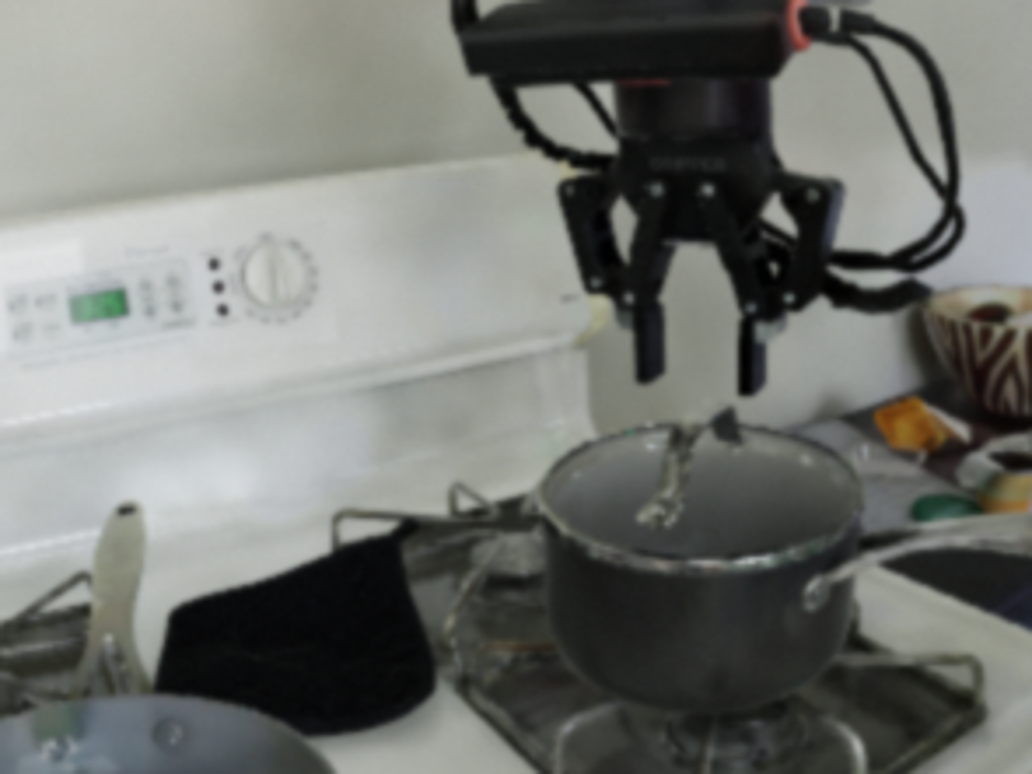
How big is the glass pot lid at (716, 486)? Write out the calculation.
Actual size ≈ 16.8 cm
Endpoints: (538, 486), (864, 486)
Size in pixels = 864 − 538 = 326 px
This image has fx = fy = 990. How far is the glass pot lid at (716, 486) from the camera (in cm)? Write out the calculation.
Depth = focal length × actual size ÷ size in pixels = 990 × 16.8 ÷ 326 = 51.0 cm
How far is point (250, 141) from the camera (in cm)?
95.9
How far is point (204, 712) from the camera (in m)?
0.410
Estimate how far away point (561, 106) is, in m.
1.124
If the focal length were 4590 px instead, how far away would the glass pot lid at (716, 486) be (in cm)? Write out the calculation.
Depth = focal length × actual size ÷ size in pixels = 4590 × 16.8 ÷ 326 = 236.5 cm
